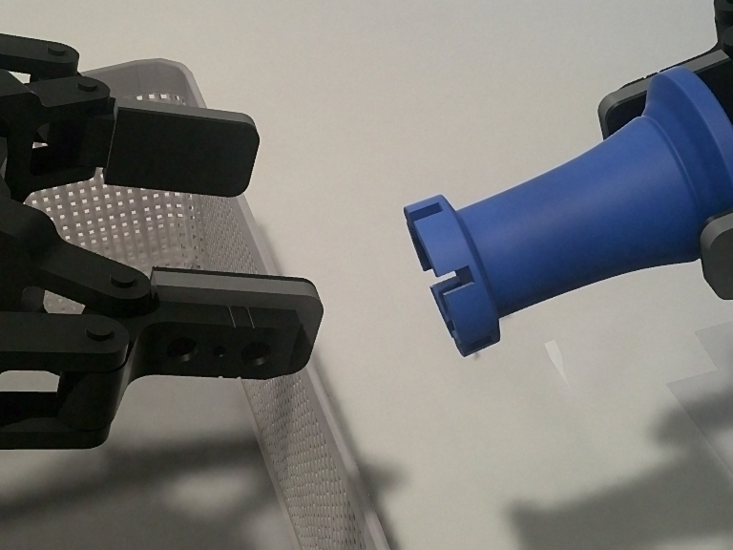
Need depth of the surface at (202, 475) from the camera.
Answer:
548 mm
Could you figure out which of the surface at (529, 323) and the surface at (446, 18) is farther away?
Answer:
the surface at (446, 18)
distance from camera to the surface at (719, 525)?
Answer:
509 mm
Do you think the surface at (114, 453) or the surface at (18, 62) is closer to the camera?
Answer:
the surface at (18, 62)
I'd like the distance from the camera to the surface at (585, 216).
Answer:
331 mm
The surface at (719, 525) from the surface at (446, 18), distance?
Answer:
440 mm
